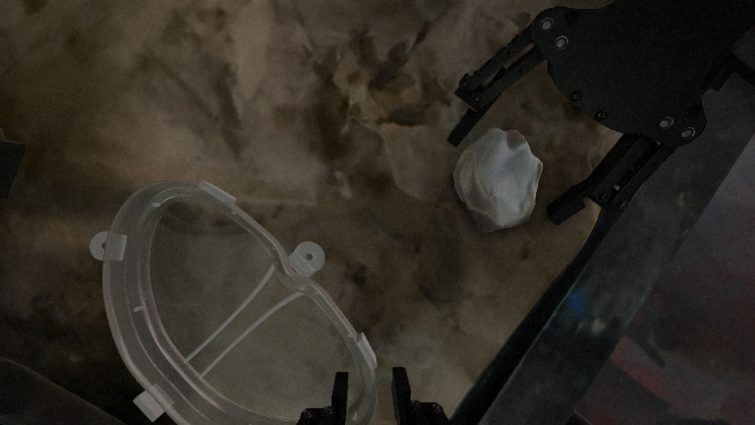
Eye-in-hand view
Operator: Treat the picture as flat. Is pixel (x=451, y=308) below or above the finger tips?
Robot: Above.
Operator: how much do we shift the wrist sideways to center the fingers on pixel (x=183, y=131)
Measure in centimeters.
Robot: Left by 12.3 cm.
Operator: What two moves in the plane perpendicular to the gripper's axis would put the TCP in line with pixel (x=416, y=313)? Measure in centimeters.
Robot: Right by 3.2 cm and up by 2.6 cm.
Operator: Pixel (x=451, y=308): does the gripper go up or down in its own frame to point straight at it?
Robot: Up.
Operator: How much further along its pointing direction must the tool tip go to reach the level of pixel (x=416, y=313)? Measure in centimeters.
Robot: 3.1 cm.
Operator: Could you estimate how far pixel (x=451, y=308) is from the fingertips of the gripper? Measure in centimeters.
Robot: 6.9 cm.
